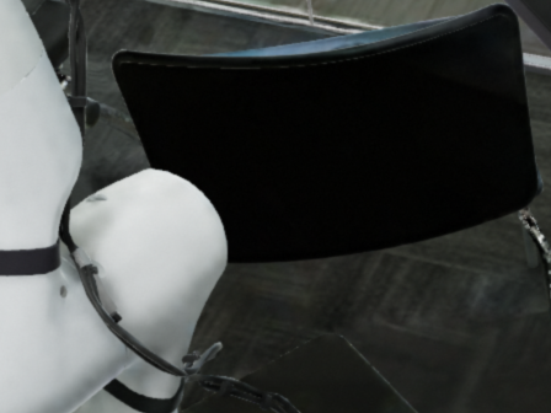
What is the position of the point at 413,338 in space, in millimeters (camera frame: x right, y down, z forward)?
(192, 183, 3055)

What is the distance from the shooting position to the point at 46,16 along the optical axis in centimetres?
289.8

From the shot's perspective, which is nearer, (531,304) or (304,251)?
(304,251)

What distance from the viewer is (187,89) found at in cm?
235.7

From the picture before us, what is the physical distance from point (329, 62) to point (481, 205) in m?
0.334

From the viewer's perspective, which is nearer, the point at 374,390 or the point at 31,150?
the point at 31,150

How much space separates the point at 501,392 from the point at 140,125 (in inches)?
30.75

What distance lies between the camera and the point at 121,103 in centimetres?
348.7

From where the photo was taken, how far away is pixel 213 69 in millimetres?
2323

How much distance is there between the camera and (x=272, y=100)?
7.667 feet

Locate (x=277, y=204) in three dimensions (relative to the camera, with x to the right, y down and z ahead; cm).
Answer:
(0.2, -0.2, 246.4)

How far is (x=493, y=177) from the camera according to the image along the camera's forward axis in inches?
98.65

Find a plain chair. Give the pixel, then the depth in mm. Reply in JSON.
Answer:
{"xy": [421, 114], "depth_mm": 2383}

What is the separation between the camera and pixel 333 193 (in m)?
2.450

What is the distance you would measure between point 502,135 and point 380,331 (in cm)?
66.5

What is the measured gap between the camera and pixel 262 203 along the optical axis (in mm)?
2464

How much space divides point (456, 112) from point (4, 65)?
3.592 ft

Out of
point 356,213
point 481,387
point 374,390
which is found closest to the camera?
point 374,390
